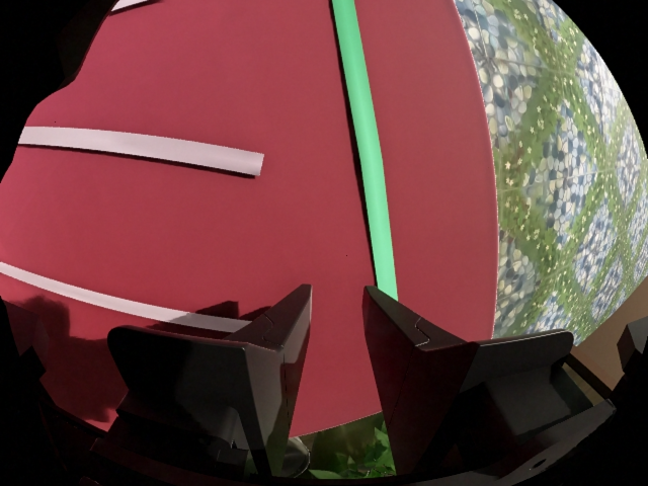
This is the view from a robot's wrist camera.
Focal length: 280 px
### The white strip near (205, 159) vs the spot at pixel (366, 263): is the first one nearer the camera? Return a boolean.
True

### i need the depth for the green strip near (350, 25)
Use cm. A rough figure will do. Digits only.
10

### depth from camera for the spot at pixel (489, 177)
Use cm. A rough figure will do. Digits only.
13

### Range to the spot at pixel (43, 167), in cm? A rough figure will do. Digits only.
9

